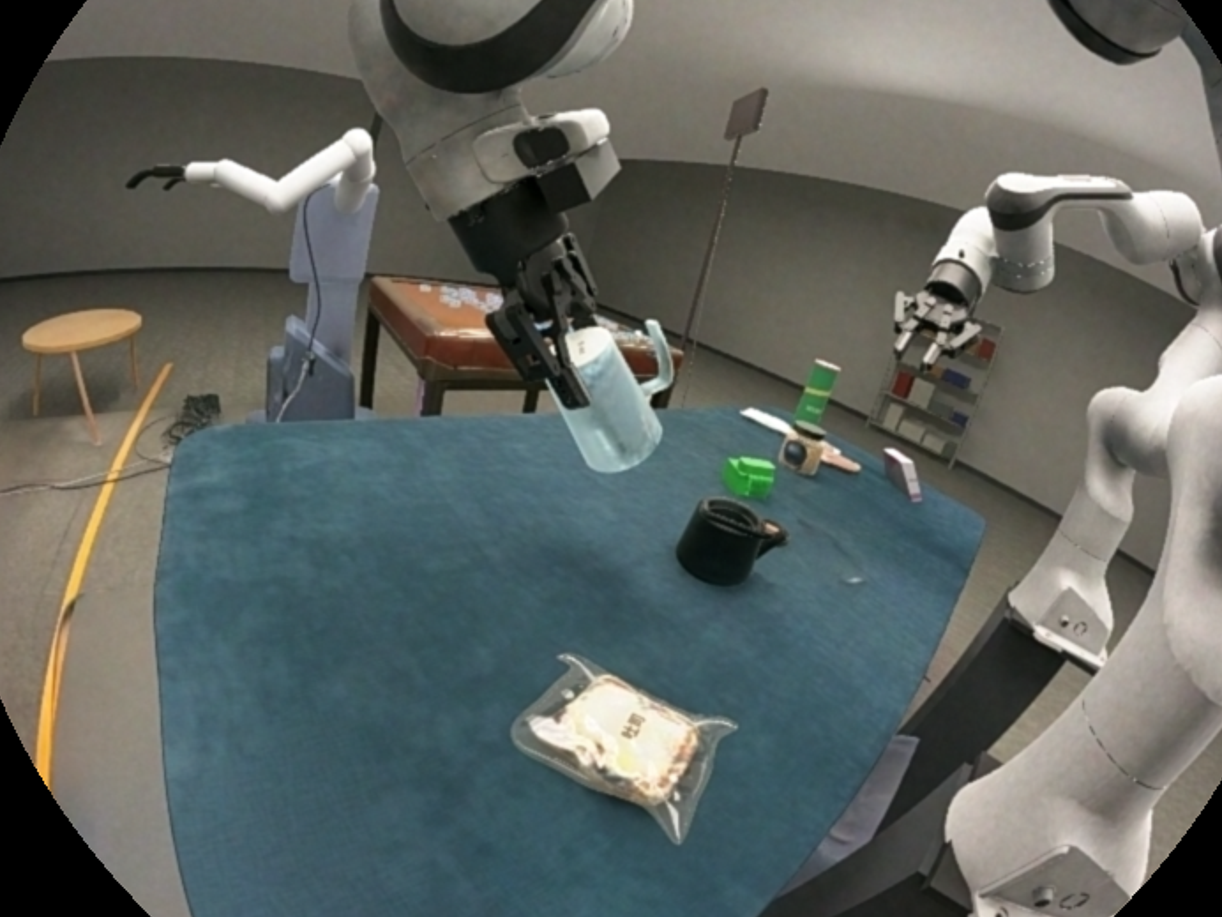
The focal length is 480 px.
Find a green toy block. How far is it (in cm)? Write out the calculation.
Position in the image: (746, 470)
Edge pixels: (722, 473), (773, 480)
Size in pixels = √((773 − 722)² + (480 − 473)²) = 51 px
True size ≈ 8.2 cm
Depth = focal length × true size ÷ size in pixels = 480 × 8.2 ÷ 51 = 77.2 cm
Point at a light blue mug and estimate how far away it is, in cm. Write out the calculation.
Position in the image: (599, 430)
Edge pixels: (589, 327), (651, 452)
Size in pixels = √((651 − 589)² + (452 − 327)²) = 140 px
True size ≈ 11.8 cm
Depth = focal length × true size ÷ size in pixels = 480 × 11.8 ÷ 140 = 40.5 cm
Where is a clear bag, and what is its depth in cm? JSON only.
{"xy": [611, 727], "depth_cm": 26.5}
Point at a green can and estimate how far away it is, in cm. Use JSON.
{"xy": [823, 382], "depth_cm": 112.9}
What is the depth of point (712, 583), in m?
0.48
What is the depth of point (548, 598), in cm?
40.2
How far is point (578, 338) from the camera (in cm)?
38.5
